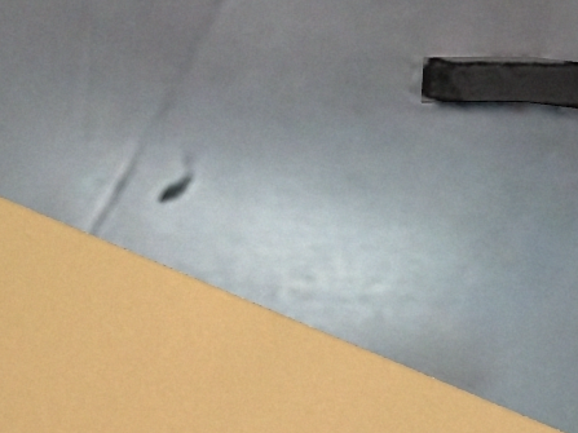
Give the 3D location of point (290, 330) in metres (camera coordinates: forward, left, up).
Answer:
(1.263, -0.001, -0.052)

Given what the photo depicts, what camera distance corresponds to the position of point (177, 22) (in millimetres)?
1858

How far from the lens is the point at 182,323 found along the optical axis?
4.179 ft

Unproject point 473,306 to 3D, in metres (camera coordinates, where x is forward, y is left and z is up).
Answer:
(1.724, -0.115, -0.056)

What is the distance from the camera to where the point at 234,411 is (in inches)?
49.14

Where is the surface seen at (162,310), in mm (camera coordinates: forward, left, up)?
(1279, 58, -43)

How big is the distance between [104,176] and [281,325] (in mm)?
564

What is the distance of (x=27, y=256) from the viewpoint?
1305 millimetres

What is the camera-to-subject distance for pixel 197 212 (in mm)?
1788

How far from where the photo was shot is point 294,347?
125.8 centimetres

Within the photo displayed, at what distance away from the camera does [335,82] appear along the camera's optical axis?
5.960ft

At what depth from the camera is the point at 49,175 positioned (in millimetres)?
1819

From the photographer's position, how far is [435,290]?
173.4 cm
